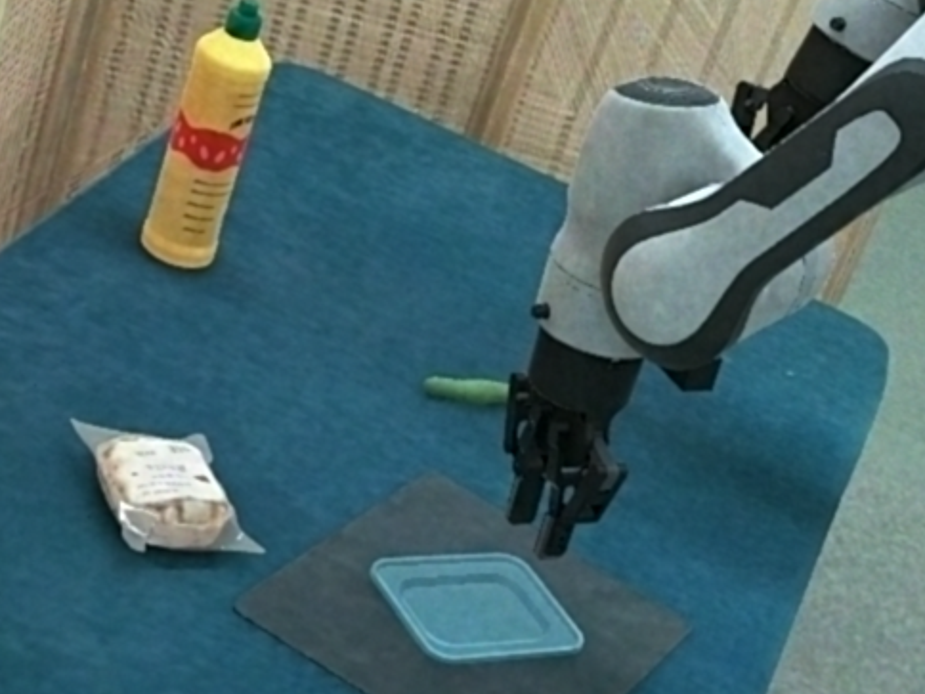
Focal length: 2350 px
From the image, the width of the yellow bottle at (211, 169) is estimated at 0.06 m.
The span of the yellow bottle at (211, 169) along its longest direction is 0.20 m.
